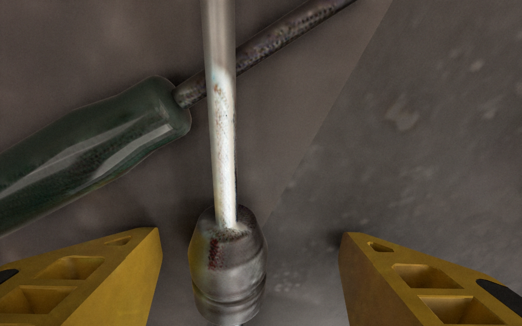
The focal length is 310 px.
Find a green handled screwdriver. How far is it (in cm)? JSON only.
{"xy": [89, 132], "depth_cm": 6.0}
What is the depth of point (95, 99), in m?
0.072
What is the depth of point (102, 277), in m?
0.065
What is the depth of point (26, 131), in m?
0.076
